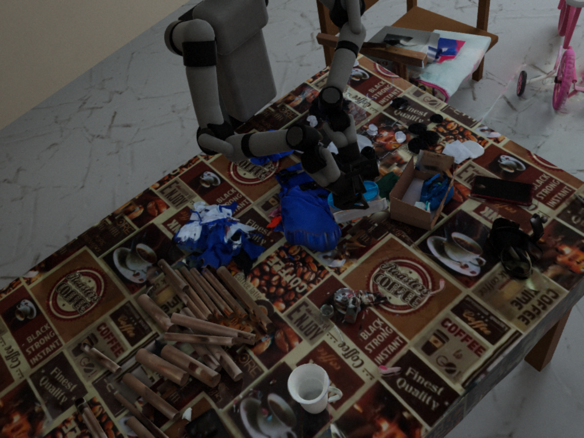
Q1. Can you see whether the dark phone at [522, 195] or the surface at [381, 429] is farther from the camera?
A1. dark phone at [522, 195]

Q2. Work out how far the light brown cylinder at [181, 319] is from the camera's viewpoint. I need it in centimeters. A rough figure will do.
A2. 153

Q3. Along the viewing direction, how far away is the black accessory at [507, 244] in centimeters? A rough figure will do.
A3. 153

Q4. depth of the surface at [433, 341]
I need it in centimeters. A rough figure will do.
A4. 145

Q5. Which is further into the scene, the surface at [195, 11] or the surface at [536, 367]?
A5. surface at [536, 367]

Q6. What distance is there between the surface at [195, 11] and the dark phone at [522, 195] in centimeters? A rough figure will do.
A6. 102

